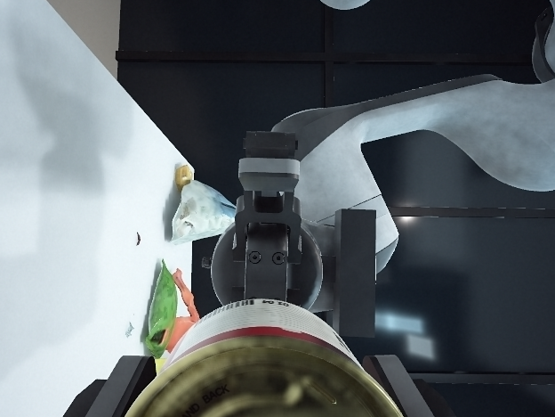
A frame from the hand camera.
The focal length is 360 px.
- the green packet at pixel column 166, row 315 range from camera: 711mm
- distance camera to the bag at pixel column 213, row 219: 896mm
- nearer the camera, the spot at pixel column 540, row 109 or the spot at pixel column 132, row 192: The spot at pixel column 540, row 109
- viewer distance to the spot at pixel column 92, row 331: 468mm
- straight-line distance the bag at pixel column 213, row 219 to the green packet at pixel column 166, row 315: 271mm
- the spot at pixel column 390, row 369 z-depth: 81mm
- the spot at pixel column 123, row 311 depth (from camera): 577mm
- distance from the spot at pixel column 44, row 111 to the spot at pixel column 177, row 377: 389mm
